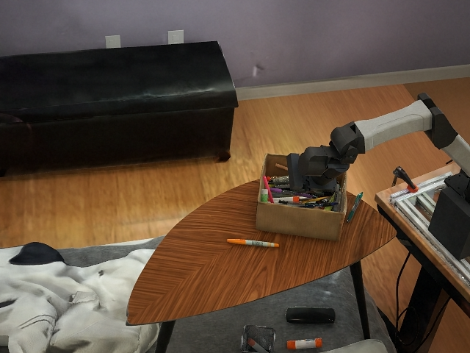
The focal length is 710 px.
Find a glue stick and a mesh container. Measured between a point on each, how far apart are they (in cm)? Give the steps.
Glue stick: at (315, 345), depth ≈ 217.2 cm
Mesh container: at (245, 349), depth ≈ 214.1 cm
Offset in the image plane ≈ 21.3 cm
Depth offset = 217.2 - 214.1 = 3.1 cm
Distance = √(offset in the image plane² + depth offset²) = √(21.3² + 3.1²) = 21.5 cm
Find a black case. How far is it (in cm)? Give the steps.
Pixel: (303, 312)
Edges: (285, 315), (336, 315)
Span in the image = 336 - 285 = 51 px
Real span ≈ 15.9 cm
Distance from the camera = focal length · real span / span in the image = 710 · 15.9 / 51 = 221.4 cm
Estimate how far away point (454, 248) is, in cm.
211.0
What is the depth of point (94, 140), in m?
3.287
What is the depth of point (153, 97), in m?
3.186
